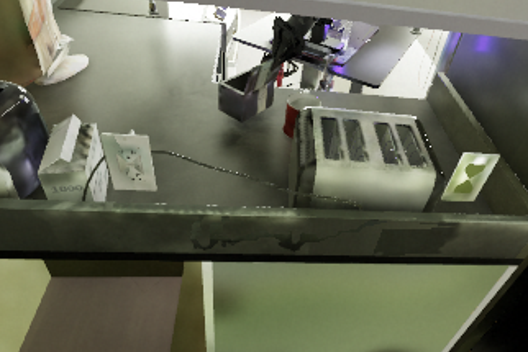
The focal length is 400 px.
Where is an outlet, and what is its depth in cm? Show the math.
Position in the image: (123, 156)
Edge pixels: (108, 165), (150, 158)
Apparent size = √((150 − 108)² + (165 − 158)²) = 43 px
Actual size ≈ 6.5 cm
Distance = focal length × actual size ÷ apparent size = 400 × 6.5 ÷ 43 = 60.5 cm
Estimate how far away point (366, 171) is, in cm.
71.7
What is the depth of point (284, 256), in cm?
79.5
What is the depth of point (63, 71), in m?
1.131
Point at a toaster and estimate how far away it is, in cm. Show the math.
Position in the image: (402, 157)
Edge pixels: (290, 153), (441, 168)
Apparent size = √((441 − 290)² + (168 − 153)²) = 152 px
Actual size ≈ 29.5 cm
Distance = focal length × actual size ÷ apparent size = 400 × 29.5 ÷ 152 = 77.6 cm
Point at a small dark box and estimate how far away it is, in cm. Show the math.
Position in the image: (241, 102)
Edge pixels: (218, 107), (275, 82)
Apparent size = √((275 − 218)² + (107 − 82)²) = 62 px
Actual size ≈ 16.8 cm
Distance = focal length × actual size ÷ apparent size = 400 × 16.8 ÷ 62 = 108.4 cm
